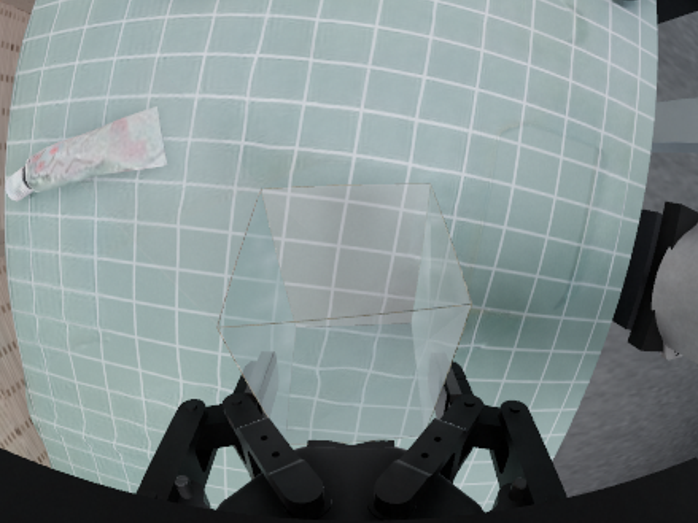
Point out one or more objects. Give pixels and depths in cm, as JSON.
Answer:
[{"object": "clear plastic box", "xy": [366, 325], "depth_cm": 11.9}]

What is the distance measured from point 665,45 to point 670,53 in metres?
0.04

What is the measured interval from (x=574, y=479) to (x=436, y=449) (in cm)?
184.7

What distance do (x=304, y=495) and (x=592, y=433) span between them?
1707 mm

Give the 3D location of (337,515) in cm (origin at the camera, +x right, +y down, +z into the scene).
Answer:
(-0.4, 7.3, 9.1)

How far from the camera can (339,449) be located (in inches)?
4.67

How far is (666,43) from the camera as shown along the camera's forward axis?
0.90m

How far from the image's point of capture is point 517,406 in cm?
13.1

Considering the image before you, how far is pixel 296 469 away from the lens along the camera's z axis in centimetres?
10.0

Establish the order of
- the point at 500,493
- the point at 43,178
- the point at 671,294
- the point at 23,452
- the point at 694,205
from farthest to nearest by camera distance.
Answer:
1. the point at 694,205
2. the point at 23,452
3. the point at 671,294
4. the point at 43,178
5. the point at 500,493

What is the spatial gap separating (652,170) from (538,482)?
4.687ft

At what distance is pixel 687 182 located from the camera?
102.1 cm

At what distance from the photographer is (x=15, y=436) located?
16.58 inches

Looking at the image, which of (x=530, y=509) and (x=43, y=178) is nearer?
(x=530, y=509)

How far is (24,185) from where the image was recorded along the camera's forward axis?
264 millimetres

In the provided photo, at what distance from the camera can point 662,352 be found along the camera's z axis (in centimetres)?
33.0

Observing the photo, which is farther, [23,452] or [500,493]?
[23,452]

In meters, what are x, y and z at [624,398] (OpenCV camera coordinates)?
(1.167, 0.571, 1.226)
